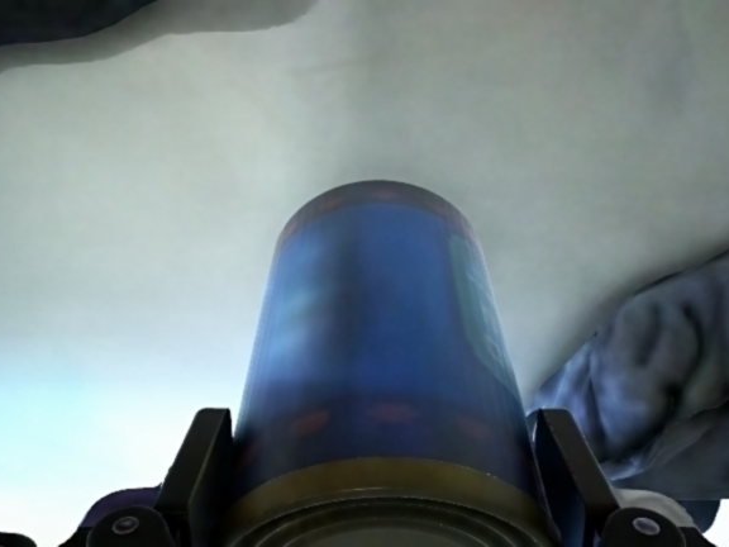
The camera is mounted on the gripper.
<question>From where the camera sits, does the surface at (452,180) lie nearer than the surface at (385,360)?</question>
<answer>No</answer>
<question>From where the camera sits, does the surface at (115,118) lie nearer than the surface at (415,437)?</question>
<answer>No</answer>
<question>Please compute the straight-line distance between the surface at (322,152) and the surface at (115,118). Give it in millimetres. Just the number.</question>
<answer>77</answer>
<question>Quick check: how far is the surface at (723,329) from the surface at (452,180) (millimetres)? Just the number.</question>
<answer>119</answer>
<question>How much distance lies between the surface at (415,437) and the surface at (106,123), point to point (millimetres)? Just the number.</question>
<answer>185</answer>
